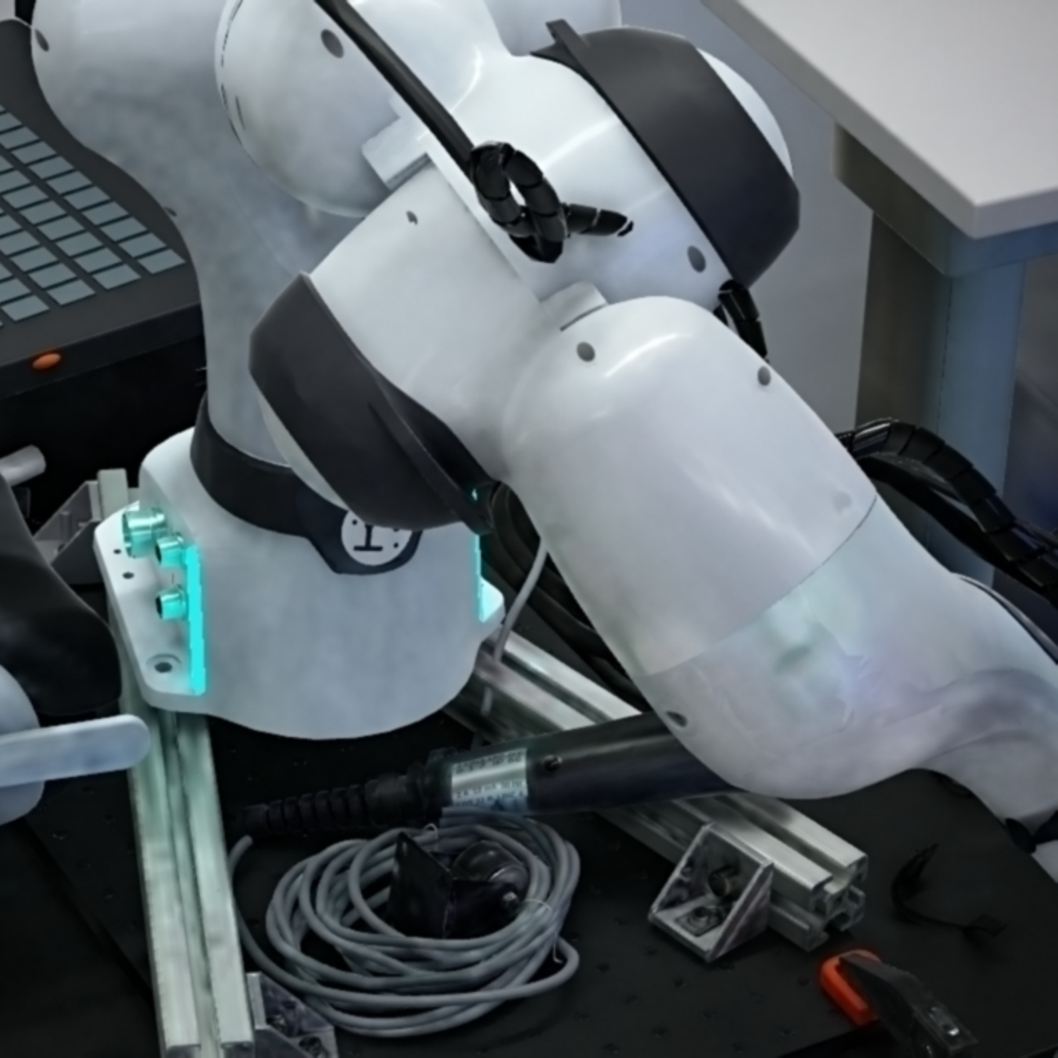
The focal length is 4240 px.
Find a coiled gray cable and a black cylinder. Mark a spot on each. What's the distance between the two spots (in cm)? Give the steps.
Coiled gray cable: pixel (368, 864), depth ≈ 196.4 cm
Black cylinder: pixel (608, 768), depth ≈ 194.7 cm
Gap in the image plane ≈ 11.9 cm
Depth gap = 196.4 - 194.7 = 1.7 cm
Total distance = √(gap in the image plane² + depth gap²) = √(11.9² + 1.7²) = 12.0 cm
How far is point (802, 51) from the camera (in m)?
2.51
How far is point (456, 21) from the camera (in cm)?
157.5
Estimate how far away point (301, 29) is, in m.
1.57
